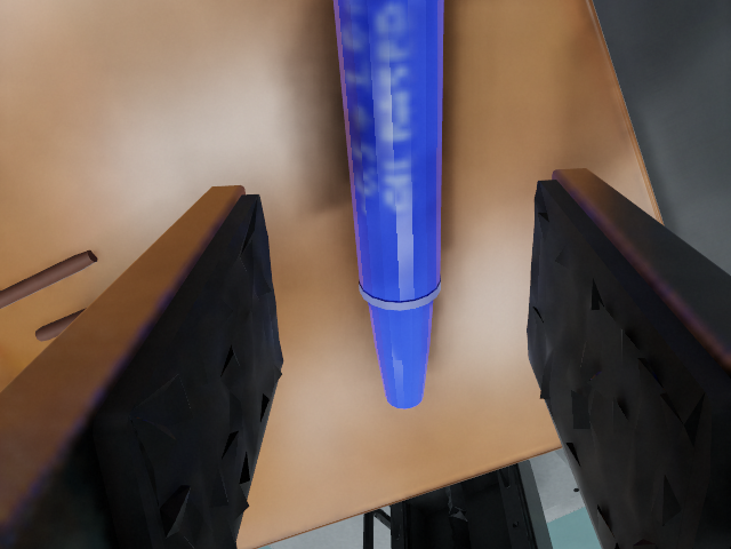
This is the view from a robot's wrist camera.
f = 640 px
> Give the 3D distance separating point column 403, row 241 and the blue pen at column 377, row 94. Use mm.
21
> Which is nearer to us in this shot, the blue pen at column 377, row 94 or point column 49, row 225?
blue pen at column 377, row 94
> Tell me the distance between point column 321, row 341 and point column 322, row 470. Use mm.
34
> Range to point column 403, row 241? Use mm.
89
